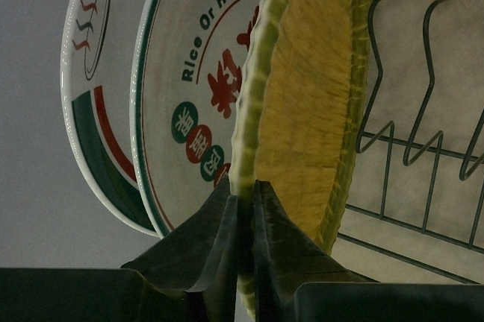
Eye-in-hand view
the black wire dish rack at pixel (463, 244) lateral offset from the fingertips ... right: 13.9 centimetres
the black wire dish rack at pixel (463, 244) forward offset from the gripper tips along the gripper's pointing direction ... 5.0 centimetres
